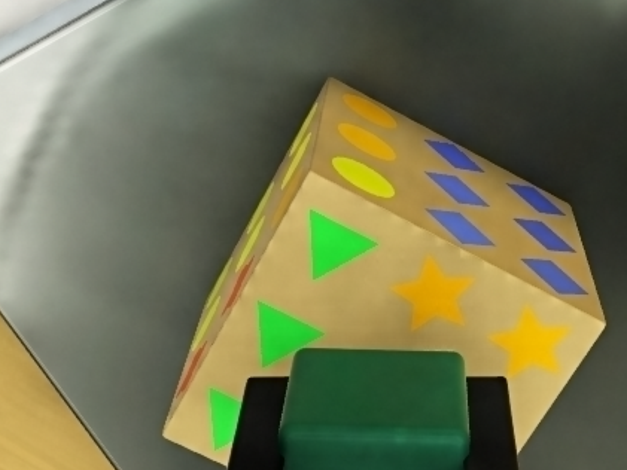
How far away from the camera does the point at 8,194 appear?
0.906ft

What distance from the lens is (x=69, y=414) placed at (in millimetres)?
326

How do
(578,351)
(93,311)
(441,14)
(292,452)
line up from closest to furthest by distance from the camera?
(292,452) → (578,351) → (441,14) → (93,311)

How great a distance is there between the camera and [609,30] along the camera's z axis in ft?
0.836

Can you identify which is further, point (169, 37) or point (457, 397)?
point (169, 37)

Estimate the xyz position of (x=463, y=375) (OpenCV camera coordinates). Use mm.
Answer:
(22, 20, 192)

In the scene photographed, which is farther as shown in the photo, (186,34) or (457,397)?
(186,34)

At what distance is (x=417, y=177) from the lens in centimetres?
23.4

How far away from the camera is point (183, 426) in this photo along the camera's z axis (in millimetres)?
230

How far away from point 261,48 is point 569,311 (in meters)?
0.084

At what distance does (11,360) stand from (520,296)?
150mm

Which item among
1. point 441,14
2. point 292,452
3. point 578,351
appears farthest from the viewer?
point 441,14

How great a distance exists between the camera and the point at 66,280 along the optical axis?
283mm

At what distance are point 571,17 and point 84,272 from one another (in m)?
0.112

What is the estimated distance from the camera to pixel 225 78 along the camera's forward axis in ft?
0.865

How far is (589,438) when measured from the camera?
289mm

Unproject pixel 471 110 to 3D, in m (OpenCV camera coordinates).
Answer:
(0.031, -0.025, 0.263)

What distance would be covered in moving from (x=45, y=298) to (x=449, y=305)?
10.3 cm

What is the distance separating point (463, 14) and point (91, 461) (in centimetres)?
14.9

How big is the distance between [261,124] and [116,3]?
0.117 ft

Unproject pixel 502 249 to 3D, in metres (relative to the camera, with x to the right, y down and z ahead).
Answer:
(0.032, 0.002, 0.224)

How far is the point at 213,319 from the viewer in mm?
244
